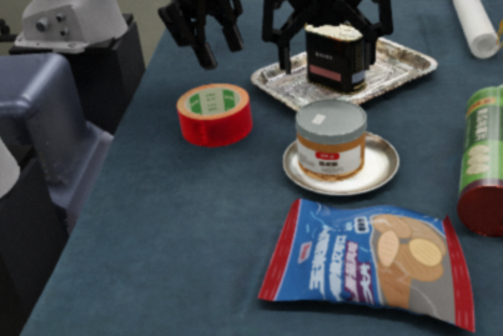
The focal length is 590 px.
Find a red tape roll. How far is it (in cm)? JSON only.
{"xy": [227, 115], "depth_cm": 78.4}
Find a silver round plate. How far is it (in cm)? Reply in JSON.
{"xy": [383, 169], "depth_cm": 71.8}
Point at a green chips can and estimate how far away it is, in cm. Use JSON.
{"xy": [497, 174], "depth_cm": 59.0}
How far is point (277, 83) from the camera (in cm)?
93.7
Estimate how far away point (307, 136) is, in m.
0.686
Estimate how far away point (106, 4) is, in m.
1.130
